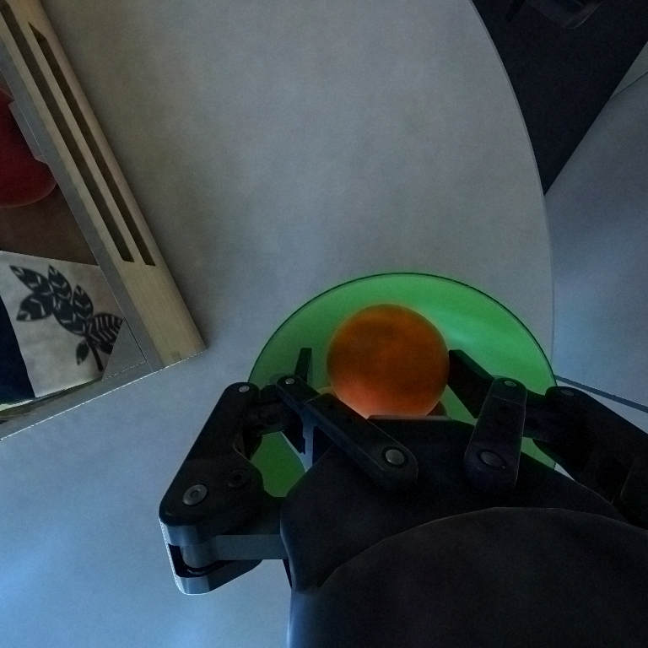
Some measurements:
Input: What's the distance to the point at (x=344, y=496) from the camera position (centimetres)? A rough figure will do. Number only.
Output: 7
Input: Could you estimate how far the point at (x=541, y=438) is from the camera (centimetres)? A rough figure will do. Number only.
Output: 11
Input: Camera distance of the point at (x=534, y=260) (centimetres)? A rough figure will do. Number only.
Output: 20
